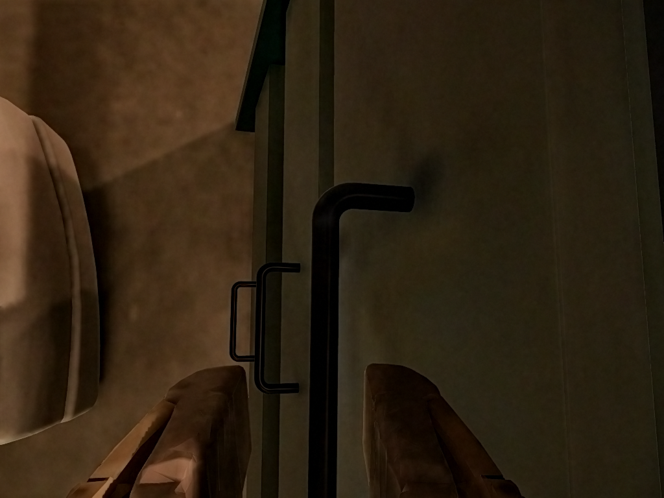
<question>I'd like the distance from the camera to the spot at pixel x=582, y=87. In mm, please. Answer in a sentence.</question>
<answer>The spot at pixel x=582, y=87 appears at a camera distance of 88 millimeters.</answer>
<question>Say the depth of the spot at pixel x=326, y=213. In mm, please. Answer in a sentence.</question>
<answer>Seen from the camera, the spot at pixel x=326, y=213 lies at a depth of 127 millimeters.</answer>
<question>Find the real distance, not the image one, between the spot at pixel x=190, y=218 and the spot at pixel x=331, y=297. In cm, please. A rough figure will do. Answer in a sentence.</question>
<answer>The Euclidean distance from the spot at pixel x=190, y=218 to the spot at pixel x=331, y=297 measures 68 centimeters.</answer>
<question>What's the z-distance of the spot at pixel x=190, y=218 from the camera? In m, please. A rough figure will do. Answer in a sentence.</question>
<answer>In this image, the depth of the spot at pixel x=190, y=218 is roughly 0.76 meters.</answer>
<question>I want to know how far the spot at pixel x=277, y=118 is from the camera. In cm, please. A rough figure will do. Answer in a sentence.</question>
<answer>The camera sees the spot at pixel x=277, y=118 at a depth of 57 centimeters.</answer>
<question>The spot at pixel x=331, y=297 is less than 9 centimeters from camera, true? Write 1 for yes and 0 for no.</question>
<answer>0</answer>
